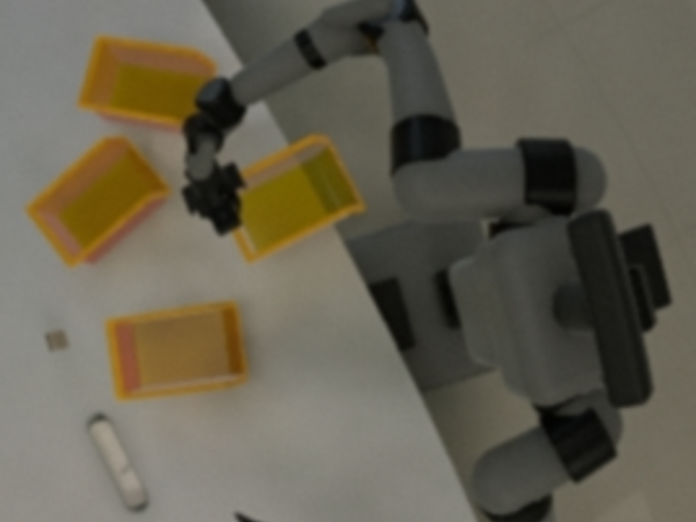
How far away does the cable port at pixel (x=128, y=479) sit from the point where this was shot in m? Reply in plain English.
The cable port at pixel (x=128, y=479) sits 1.21 metres from the camera.

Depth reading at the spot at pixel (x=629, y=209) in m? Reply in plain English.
Seen from the camera, the spot at pixel (x=629, y=209) lies at a depth of 2.10 metres.

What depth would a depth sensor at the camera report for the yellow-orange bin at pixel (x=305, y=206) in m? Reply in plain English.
The yellow-orange bin at pixel (x=305, y=206) is at a depth of 1.25 metres.

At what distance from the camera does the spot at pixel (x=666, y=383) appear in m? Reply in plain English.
From the lens, the spot at pixel (x=666, y=383) is about 2.07 metres away.

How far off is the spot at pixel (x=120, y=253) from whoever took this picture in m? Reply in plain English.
The distance from the camera to the spot at pixel (x=120, y=253) is 1.24 metres.

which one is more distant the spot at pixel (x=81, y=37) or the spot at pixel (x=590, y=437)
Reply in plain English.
Between the spot at pixel (x=81, y=37) and the spot at pixel (x=590, y=437), the one lying at greater depth is the spot at pixel (x=81, y=37).

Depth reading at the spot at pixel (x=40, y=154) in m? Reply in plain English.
Relative to the camera, the spot at pixel (x=40, y=154) sits at a depth of 1.25 metres.

